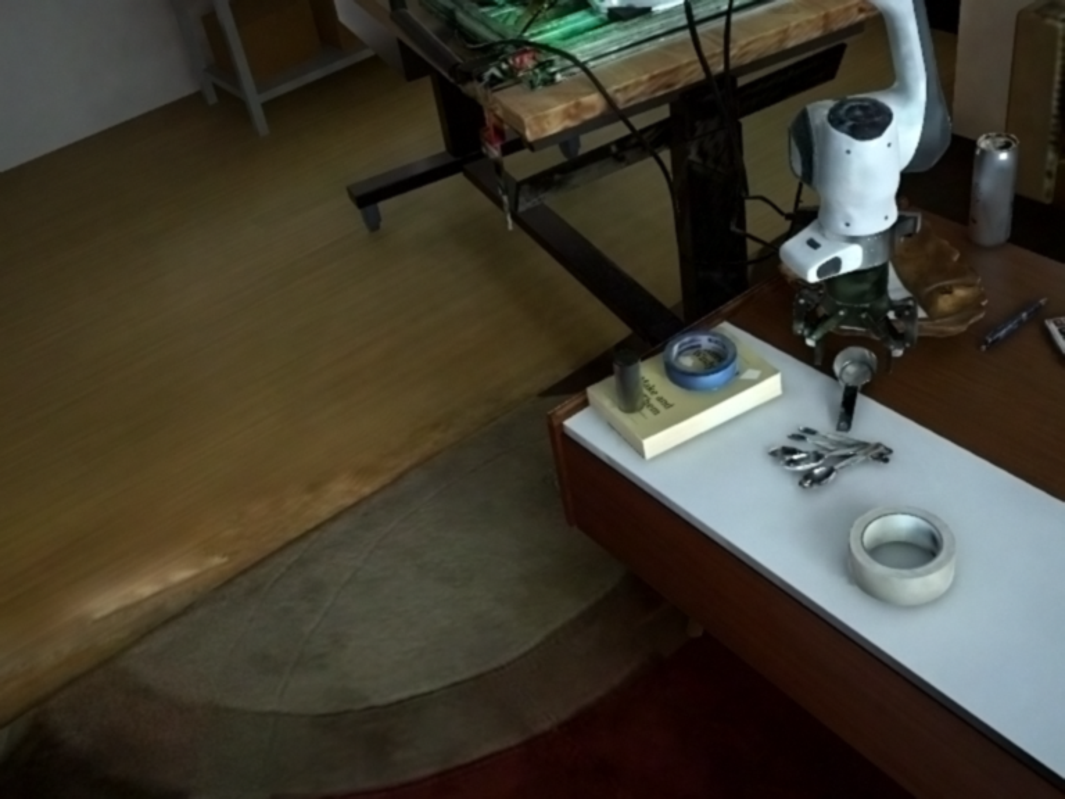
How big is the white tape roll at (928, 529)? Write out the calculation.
Physical size ~ 10.6 cm
Opposite edges: (848, 554), (955, 554)
Size in the image = 955 - 848 = 107 px
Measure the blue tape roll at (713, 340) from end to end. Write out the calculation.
Physical size ~ 9.2 cm
Opposite edges: (664, 360), (737, 360)
Size in the image = 737 - 664 = 73 px
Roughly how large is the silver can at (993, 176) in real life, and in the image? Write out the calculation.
Physical size ~ 15.9 cm
Opposite edges: (986, 246), (998, 133)
Size in the image = sqrt((998 - 986)**2 + (246 - 133)**2) = 114 px
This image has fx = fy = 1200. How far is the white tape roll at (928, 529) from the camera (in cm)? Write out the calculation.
Distance = focal length * physical size / size in the image = 1200 * 10.6 / 107 = 118.9 cm
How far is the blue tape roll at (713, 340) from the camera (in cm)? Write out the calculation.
Distance = focal length * physical size / size in the image = 1200 * 9.2 / 73 = 151.2 cm
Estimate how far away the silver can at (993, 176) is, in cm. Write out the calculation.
Distance = focal length * physical size / size in the image = 1200 * 15.9 / 114 = 167.4 cm
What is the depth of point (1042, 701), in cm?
113.4
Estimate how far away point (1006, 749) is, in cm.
112.1
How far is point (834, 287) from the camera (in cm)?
141.1
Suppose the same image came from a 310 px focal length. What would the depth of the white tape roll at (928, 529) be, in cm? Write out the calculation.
Distance = focal length * physical size / size in the image = 310 * 10.6 / 107 = 30.7 cm
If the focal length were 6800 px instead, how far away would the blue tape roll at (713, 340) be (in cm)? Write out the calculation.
Distance = focal length * physical size / size in the image = 6800 * 9.2 / 73 = 857.0 cm
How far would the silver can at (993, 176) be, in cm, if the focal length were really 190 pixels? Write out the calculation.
Distance = focal length * physical size / size in the image = 190 * 15.9 / 114 = 26.5 cm
